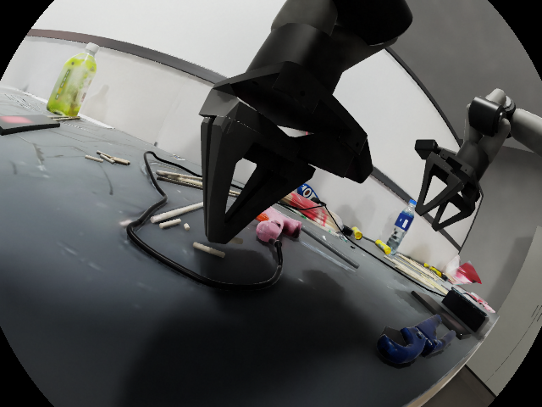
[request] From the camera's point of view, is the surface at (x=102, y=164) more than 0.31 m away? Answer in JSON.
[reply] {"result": false}
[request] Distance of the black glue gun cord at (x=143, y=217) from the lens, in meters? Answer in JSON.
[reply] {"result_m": 0.148}
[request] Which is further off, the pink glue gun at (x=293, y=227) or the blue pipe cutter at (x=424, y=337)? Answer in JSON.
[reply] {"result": "pink glue gun"}
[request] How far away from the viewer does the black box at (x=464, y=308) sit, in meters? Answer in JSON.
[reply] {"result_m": 0.272}
